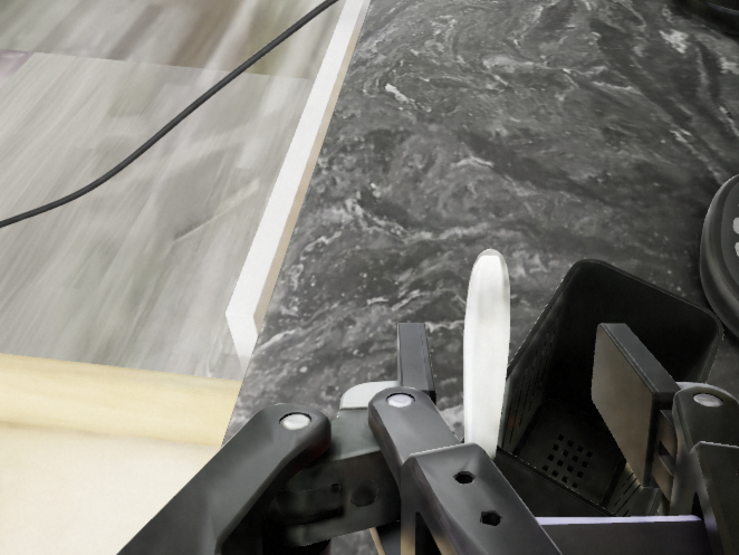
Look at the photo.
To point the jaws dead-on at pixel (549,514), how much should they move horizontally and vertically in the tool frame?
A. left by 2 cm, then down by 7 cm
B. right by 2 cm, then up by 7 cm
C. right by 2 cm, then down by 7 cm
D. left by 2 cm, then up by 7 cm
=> C. right by 2 cm, then down by 7 cm
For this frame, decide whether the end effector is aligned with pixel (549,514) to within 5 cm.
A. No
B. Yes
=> A. No
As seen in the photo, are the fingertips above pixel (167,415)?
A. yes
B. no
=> A. yes
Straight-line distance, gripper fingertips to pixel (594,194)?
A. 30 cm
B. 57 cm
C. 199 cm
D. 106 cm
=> A. 30 cm
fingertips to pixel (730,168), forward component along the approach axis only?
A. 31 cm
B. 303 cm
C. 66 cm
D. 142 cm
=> A. 31 cm
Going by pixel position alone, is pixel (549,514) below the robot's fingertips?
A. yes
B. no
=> A. yes
